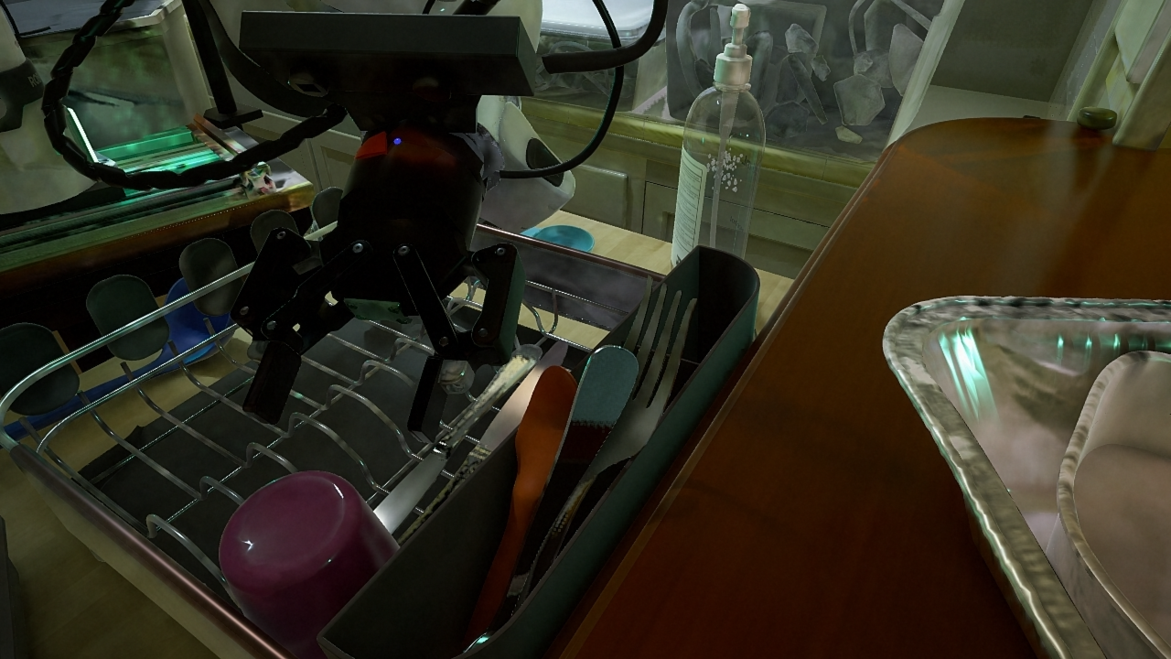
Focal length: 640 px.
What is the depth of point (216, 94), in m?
1.062
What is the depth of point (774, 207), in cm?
108.5
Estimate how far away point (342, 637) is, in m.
0.214
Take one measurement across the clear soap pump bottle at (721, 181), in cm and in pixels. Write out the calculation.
Physical size ≈ 7.8 cm
Edge pixels: (678, 177), (757, 185)
Apparent size = √((757 − 678)² + (185 − 177)²) = 79 px
